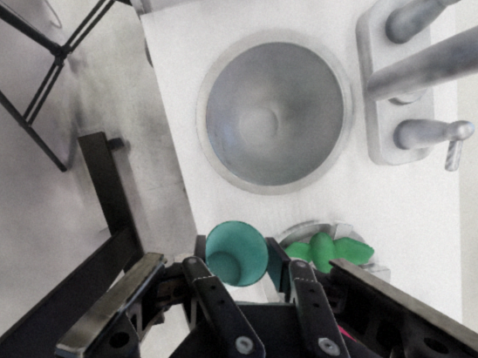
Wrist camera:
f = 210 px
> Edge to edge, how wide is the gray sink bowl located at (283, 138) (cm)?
16.5 cm
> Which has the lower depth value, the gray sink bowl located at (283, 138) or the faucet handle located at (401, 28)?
The faucet handle
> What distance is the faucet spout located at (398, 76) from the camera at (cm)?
11.6 cm
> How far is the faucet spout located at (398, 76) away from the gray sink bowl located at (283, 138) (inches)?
6.6 in
